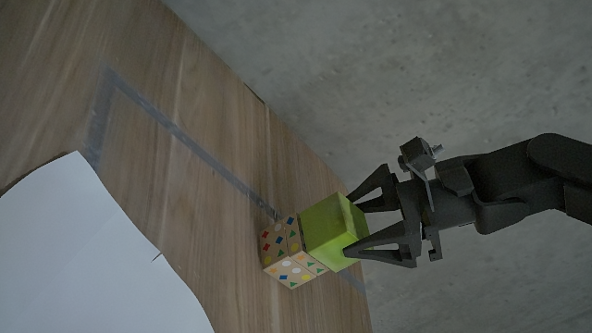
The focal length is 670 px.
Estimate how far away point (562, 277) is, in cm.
134.5
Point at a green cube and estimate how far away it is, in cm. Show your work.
Location: (322, 219)
Edges: (318, 202), (353, 263)
Size in pixels = √((353 - 318)² + (263 - 202)²) = 70 px
Actual size ≈ 7.8 cm
Depth = focal length · actual size / size in pixels = 670 · 7.8 / 70 = 74.7 cm
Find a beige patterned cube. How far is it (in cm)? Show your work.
Location: (286, 239)
Edges: (271, 225), (303, 282)
Size in pixels = √((303 - 271)² + (282 - 225)²) = 65 px
Actual size ≈ 7.4 cm
Depth = focal length · actual size / size in pixels = 670 · 7.4 / 65 = 76.3 cm
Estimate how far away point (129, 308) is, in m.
0.53
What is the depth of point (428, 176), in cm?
112.9
